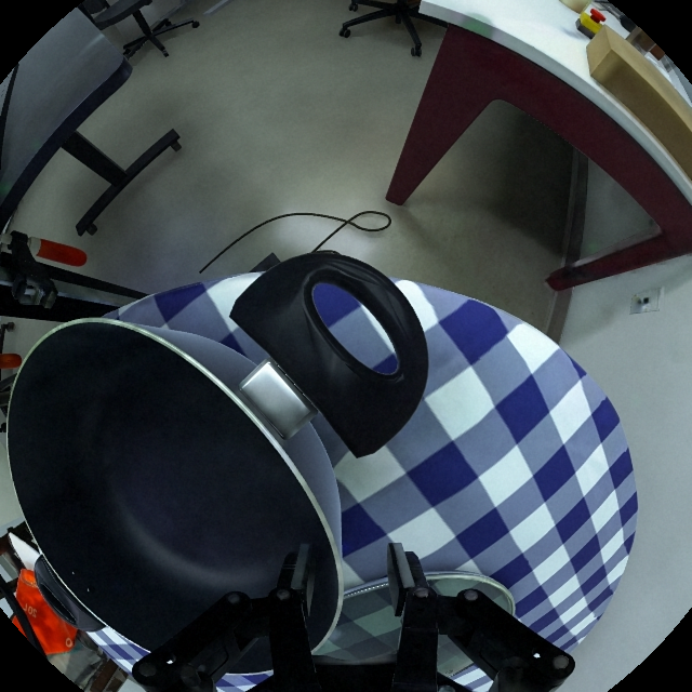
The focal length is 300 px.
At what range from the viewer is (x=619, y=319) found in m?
0.595

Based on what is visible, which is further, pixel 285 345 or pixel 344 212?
pixel 344 212

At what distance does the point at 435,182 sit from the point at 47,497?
4.129ft

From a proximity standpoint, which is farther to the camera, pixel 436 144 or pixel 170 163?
pixel 170 163

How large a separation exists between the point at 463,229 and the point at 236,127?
1.025m

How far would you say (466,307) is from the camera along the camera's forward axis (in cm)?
21.1

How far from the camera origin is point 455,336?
211 mm

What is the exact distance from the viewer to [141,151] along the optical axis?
96.4 cm

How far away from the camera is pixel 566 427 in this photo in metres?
0.211

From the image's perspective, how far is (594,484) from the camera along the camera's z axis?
0.691 feet

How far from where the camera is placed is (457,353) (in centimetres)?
21.1

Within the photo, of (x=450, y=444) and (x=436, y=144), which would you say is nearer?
(x=450, y=444)

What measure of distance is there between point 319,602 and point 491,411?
18.5cm

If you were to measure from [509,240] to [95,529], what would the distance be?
130.1cm

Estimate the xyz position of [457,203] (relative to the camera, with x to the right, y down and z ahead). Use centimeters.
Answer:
(41.6, -52.8, 97.1)

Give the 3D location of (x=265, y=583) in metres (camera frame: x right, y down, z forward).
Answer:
(-0.069, 0.203, 0.192)

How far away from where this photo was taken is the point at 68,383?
0.508 ft
